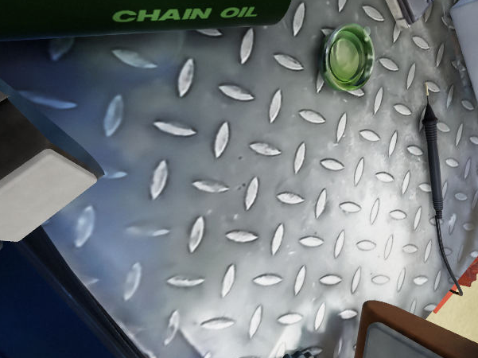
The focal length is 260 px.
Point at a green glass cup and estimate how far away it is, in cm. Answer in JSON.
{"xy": [343, 44], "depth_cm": 20.7}
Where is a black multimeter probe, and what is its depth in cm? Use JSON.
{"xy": [430, 132], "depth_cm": 25.2}
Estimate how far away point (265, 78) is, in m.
0.187
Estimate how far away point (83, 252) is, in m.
0.152
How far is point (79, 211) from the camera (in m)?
0.149
